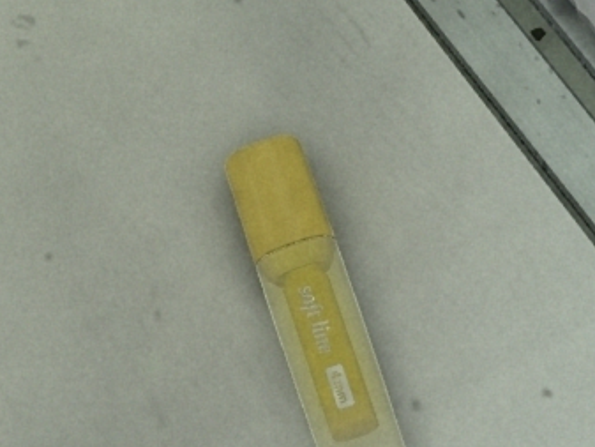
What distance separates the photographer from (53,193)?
3.834 feet

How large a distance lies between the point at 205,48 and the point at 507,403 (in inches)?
6.27

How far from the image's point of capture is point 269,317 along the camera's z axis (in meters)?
1.134

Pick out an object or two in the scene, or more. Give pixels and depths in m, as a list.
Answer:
- yellow marker (315,348): 1.106 m

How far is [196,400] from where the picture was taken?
1.124m

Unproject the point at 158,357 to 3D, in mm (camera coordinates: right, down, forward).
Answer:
(-41, 40, 1134)

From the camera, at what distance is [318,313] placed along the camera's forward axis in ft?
3.646

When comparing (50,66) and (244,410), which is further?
(50,66)

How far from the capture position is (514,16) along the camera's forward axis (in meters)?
1.196

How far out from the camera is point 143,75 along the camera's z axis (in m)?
1.184

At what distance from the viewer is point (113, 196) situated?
3.820 feet

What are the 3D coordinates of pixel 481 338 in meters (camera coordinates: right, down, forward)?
(0.053, 0.033, 1.118)

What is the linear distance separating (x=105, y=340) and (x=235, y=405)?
0.155 feet

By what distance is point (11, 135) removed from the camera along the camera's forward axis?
3.878ft

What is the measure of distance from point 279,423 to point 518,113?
0.128 metres

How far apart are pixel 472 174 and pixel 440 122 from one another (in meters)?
0.021
